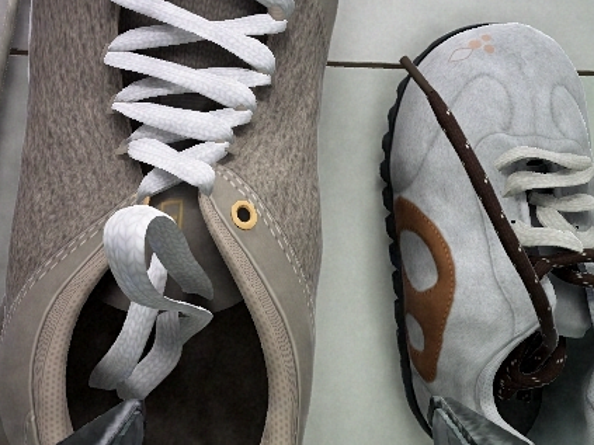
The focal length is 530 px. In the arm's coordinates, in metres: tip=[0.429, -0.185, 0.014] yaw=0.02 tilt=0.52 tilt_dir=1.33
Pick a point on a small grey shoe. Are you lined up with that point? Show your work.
Small grey shoe: at (521, 230)
Spot straight below the gripper: (268, 371)
Offset right in the picture ≈ 0.089 m
Offset up in the picture ≈ 0.033 m
Picture right, in the arm's axes = (cos(yaw), sin(yaw)) = (cos(0.02), sin(0.02)) = (1.000, 0.020)
Picture up, in the arm's axes = (-sin(yaw), cos(yaw)) = (-0.020, 1.000)
Move = offset right · picture right + offset up · picture up = 0.089 · (1.000, 0.020) + 0.033 · (-0.020, 1.000) = (0.088, 0.035) m
New position = tip + move = (0.429, -0.185) + (0.088, 0.035) = (0.517, -0.150) m
Length of the move = √(0.088² + 0.035²) = 0.095 m
Lined up (within 0.02 m)? 0.095 ≥ 0.02, so no
